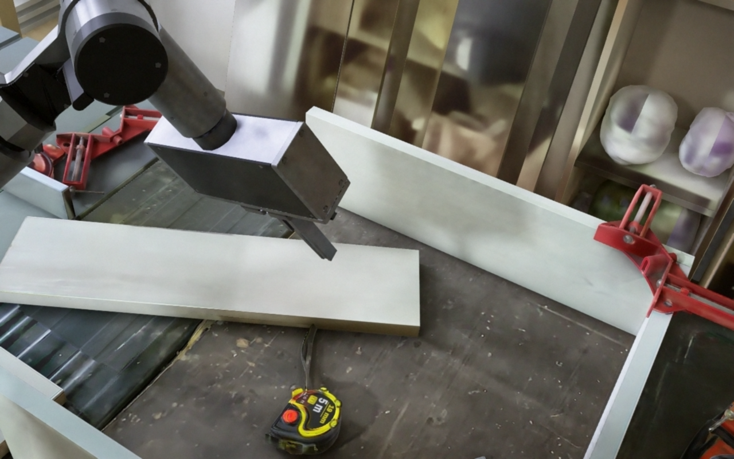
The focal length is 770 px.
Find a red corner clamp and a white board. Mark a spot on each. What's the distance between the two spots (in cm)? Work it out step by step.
Red corner clamp: at (702, 298), depth ~ 76.1 cm
White board: at (252, 269), depth ~ 89.6 cm
Gap in the image plane ~ 46.2 cm
Depth gap = 89.6 - 76.1 = 13.5 cm
Straight-line distance = sqrt(gap in the image plane**2 + depth gap**2) = sqrt(46.2**2 + 13.5**2) = 48.1 cm
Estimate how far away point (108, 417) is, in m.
0.76
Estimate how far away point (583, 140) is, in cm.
184.2
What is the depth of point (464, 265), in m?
0.96
